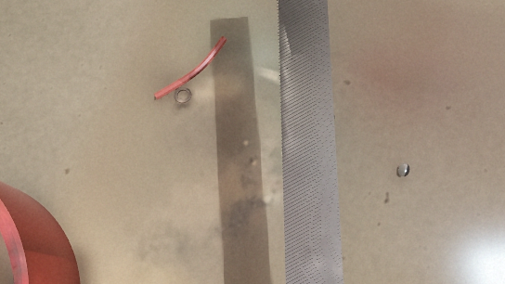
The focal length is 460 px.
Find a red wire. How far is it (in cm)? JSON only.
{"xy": [210, 58], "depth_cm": 26.3}
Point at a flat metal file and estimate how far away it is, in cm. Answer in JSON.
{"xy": [301, 56], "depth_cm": 18.7}
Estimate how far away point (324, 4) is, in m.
0.189
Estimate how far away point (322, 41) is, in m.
0.187
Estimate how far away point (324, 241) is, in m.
0.178
